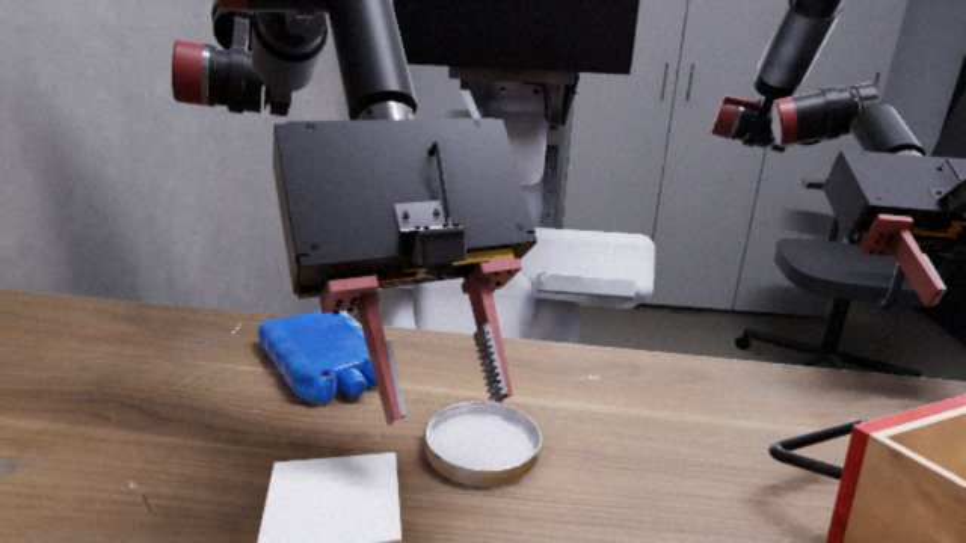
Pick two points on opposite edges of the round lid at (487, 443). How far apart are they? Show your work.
True span ≈ 8.7 cm
Opposite edges: (425, 443), (541, 443)
Span in the image = 541 - 425 = 116 px
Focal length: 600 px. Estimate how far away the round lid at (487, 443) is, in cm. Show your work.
Depth = focal length · true span / span in the image = 600 · 8.7 / 116 = 45.0 cm
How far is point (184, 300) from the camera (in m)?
1.422
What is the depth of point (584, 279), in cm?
82.3
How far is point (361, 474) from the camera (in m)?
0.326
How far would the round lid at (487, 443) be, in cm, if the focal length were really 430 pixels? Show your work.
Depth = focal length · true span / span in the image = 430 · 8.7 / 116 = 32.2 cm
